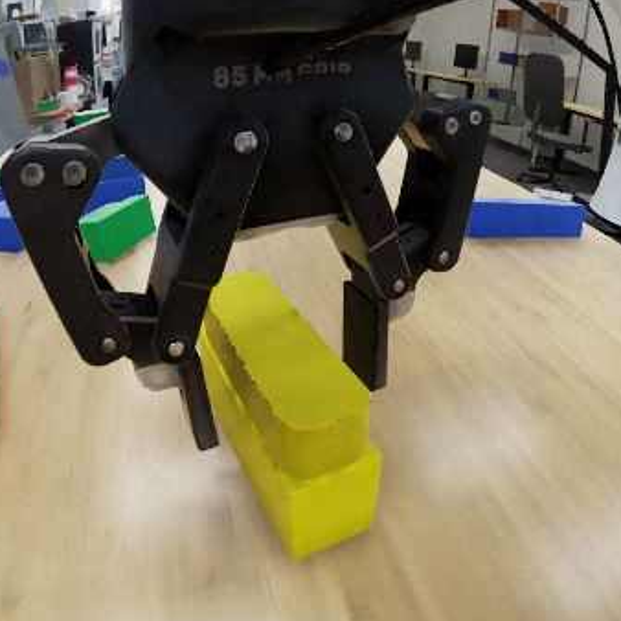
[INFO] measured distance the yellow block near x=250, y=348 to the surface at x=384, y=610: 9.3 cm
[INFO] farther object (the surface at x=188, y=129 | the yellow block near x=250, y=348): the yellow block near x=250, y=348
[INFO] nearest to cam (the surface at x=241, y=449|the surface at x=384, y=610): the surface at x=384, y=610
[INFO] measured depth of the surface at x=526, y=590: 13.1 cm
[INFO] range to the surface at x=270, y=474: 13.9 cm
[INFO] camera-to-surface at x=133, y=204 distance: 35.1 cm
